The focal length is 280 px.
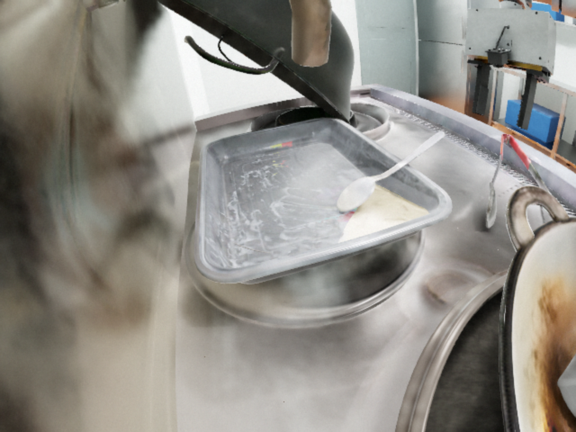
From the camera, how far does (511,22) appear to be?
228 mm

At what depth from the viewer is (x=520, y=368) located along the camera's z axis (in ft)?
0.367

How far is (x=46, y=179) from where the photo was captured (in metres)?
0.120

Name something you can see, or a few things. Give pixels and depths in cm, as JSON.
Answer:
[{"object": "curved metal faucet", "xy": [312, 19], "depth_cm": 6.1}, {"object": "grey metal tray", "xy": [292, 202], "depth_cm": 34.7}, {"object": "spoon", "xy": [363, 193], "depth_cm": 30.2}]

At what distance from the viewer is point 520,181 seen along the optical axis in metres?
0.407

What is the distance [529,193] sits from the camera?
0.191 m

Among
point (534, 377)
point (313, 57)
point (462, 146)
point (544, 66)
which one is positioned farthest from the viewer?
point (462, 146)

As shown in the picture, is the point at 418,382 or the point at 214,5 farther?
the point at 214,5

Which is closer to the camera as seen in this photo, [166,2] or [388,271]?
[388,271]

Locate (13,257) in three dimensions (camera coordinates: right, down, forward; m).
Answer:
(-0.129, 0.020, 0.084)

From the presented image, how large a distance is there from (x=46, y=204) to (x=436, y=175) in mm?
543

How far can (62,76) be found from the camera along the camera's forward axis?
14.0 centimetres

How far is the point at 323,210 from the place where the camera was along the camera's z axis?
1.066 feet

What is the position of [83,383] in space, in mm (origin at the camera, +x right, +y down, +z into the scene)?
(-113, 93, 103)

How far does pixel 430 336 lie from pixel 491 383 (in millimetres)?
81

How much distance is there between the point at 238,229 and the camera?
31.7cm

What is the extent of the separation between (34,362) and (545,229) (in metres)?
0.366

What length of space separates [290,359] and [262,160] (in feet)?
1.064
